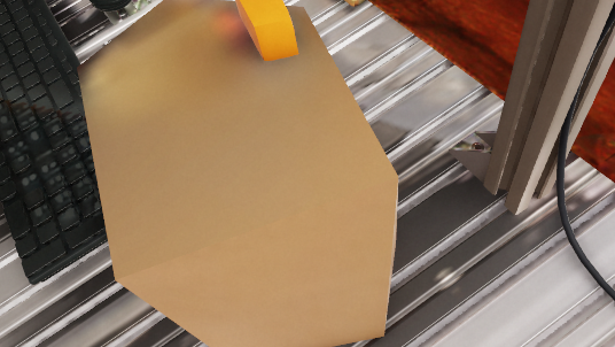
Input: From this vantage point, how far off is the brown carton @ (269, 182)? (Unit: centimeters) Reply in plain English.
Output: From the viewpoint of this photo, the brown carton @ (269, 182) is 18.6 centimeters away.
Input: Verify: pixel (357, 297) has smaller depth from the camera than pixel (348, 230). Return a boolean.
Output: False
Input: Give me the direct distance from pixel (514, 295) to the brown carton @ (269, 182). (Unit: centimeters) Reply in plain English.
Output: The Euclidean distance from pixel (514, 295) to the brown carton @ (269, 182) measures 21.1 centimeters.
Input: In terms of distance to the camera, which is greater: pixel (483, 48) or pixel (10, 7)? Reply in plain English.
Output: In this photo, of pixel (483, 48) and pixel (10, 7), the more distant one is pixel (10, 7).
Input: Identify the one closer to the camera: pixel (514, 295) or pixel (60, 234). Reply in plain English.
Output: Checking pixel (514, 295) against pixel (60, 234), the one with less depth is pixel (514, 295).
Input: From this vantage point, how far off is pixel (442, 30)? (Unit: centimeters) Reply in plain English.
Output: Measured from the camera, pixel (442, 30) is 44.3 centimeters away.
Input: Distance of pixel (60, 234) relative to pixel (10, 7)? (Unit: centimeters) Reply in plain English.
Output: The actual distance between pixel (10, 7) and pixel (60, 234) is close to 30.6 centimeters.
